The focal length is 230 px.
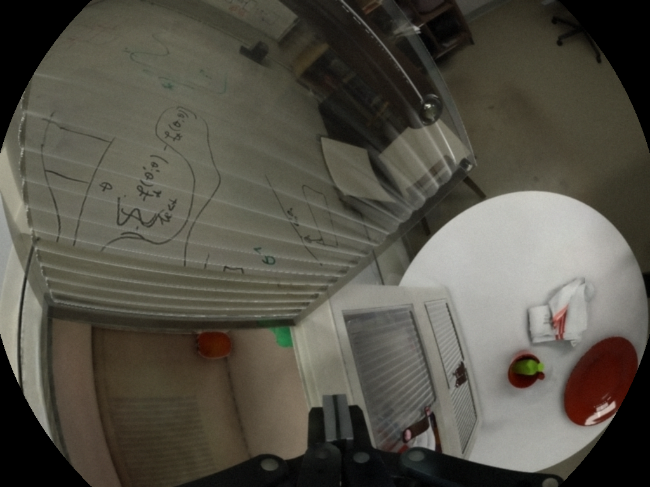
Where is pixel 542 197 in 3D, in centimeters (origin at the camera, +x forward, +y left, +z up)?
(44.9, -62.1, 13.2)

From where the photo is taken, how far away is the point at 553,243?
41.5 cm

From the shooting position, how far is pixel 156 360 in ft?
0.935

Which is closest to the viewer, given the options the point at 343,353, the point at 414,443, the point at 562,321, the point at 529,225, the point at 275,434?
the point at 343,353

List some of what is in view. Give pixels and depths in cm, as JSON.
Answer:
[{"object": "red striped towel", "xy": [574, 312], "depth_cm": 31.8}, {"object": "tomato", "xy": [222, 342], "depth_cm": 35.2}]

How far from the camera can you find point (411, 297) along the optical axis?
0.400 metres

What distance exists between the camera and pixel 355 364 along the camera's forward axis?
22.1cm

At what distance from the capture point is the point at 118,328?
0.834ft

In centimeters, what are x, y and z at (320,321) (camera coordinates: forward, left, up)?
(21.8, 0.5, -7.6)

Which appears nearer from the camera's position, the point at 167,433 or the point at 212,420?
the point at 167,433

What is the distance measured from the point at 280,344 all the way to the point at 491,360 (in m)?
0.621

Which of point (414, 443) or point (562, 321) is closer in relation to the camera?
point (414, 443)

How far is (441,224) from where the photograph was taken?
1.368m

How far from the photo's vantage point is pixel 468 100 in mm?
1280

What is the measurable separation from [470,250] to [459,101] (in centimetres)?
145.4

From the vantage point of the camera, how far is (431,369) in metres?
0.338

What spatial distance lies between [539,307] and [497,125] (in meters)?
1.352

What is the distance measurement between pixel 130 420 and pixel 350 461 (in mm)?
401
